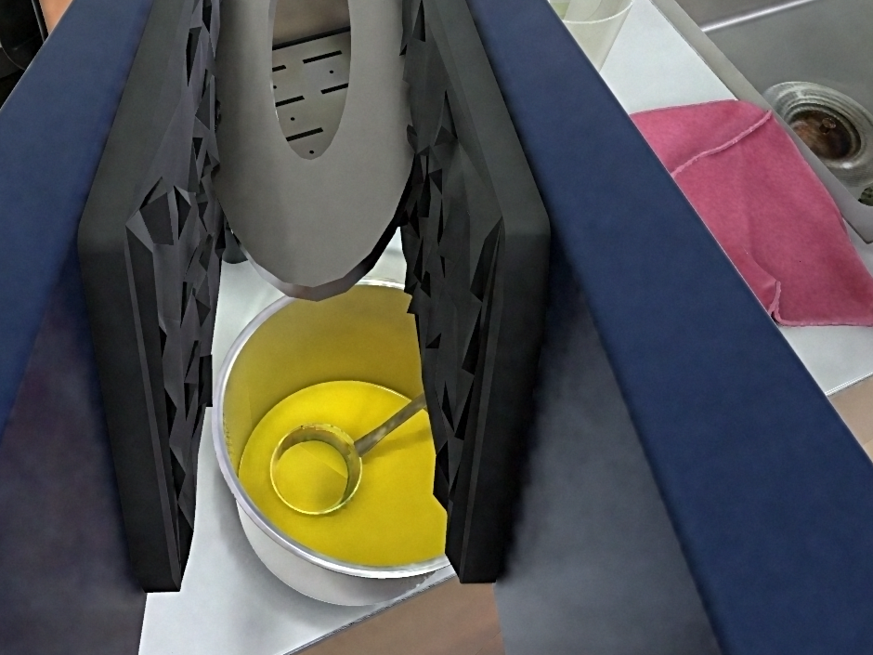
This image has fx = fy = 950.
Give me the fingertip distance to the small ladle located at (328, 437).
Close to 42.0 cm.
